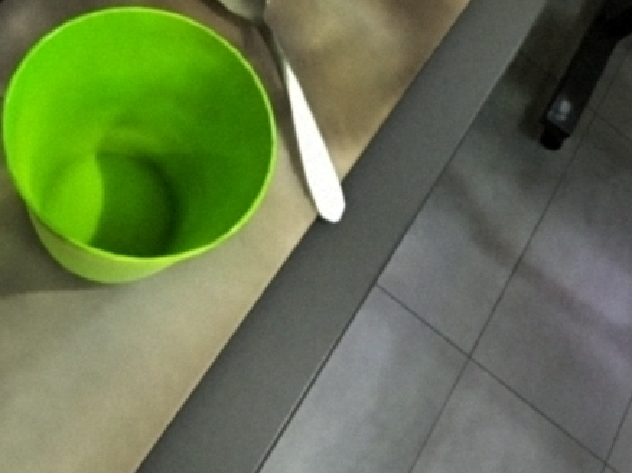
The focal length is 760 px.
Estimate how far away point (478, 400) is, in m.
1.278
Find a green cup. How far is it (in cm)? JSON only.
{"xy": [136, 143], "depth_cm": 32.1}
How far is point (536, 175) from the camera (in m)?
1.465
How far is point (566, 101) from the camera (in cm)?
143.6
